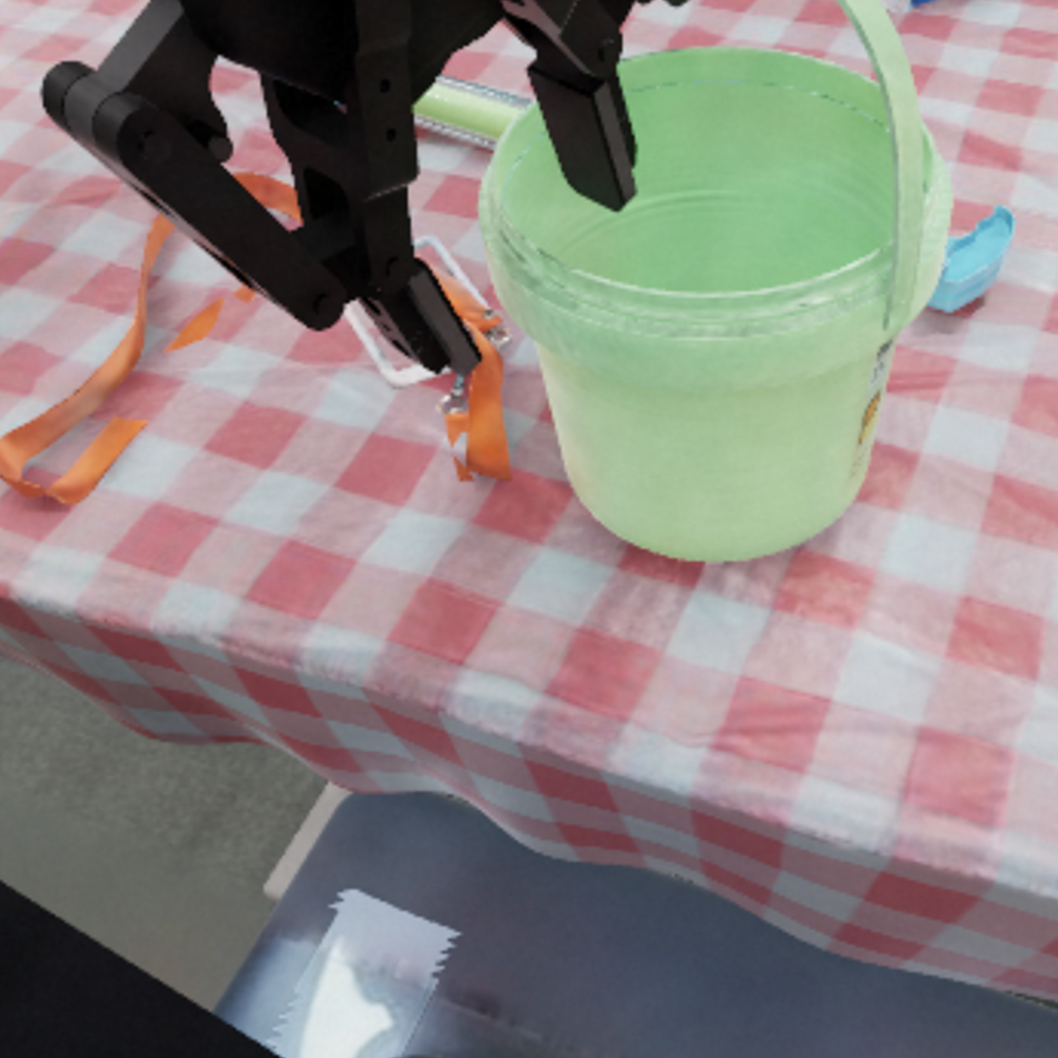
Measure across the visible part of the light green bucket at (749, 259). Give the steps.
Real span ≈ 14.6 cm
Edge pixels: (497, 146), (924, 306)
Span in the image = √((924 − 497)² + (306 − 146)²) = 456 px
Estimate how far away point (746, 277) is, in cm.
41.7
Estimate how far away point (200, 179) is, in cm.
18.1
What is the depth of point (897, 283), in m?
0.282
